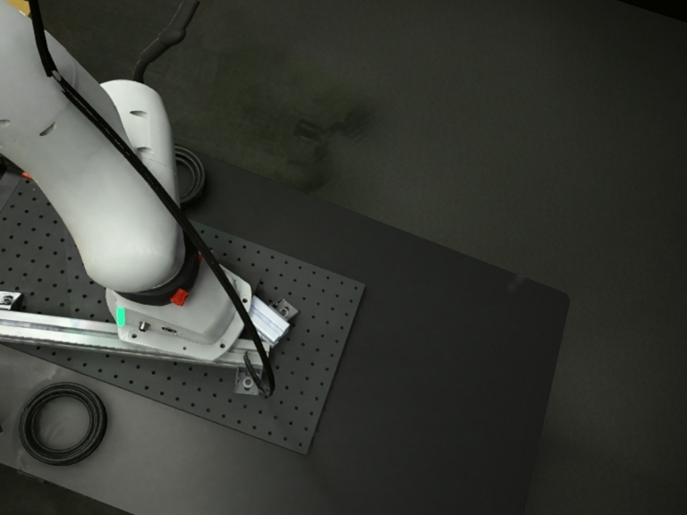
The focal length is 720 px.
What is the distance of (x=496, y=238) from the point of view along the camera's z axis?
2.190 meters

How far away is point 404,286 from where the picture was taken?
126.5 centimetres

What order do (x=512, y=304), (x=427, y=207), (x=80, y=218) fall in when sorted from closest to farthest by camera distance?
(x=80, y=218) → (x=512, y=304) → (x=427, y=207)

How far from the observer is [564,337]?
2089 millimetres

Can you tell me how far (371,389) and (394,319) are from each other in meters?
0.129

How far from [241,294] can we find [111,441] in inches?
11.55

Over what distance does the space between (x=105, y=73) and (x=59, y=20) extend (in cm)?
25.2

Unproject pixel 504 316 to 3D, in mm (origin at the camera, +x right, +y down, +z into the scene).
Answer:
(283, 103, 1271)

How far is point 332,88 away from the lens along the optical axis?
2.326 meters

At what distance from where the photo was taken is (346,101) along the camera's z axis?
2313 mm

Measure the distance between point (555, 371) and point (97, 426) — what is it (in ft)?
4.502

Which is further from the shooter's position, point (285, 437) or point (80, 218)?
point (285, 437)

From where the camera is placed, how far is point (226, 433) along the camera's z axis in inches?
44.11

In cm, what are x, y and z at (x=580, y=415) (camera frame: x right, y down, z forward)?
(65.9, 43.8, 200.1)

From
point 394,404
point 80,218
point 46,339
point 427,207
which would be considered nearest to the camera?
point 80,218

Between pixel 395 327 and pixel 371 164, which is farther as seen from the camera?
pixel 371 164

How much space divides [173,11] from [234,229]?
54.52 inches

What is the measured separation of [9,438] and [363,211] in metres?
1.290

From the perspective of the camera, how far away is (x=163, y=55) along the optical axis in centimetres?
228.3

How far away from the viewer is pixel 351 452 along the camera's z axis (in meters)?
1.137

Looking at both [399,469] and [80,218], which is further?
[399,469]

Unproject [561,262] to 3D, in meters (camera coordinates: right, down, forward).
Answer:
(0.661, 0.015, 2.188)

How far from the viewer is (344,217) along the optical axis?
1301 mm
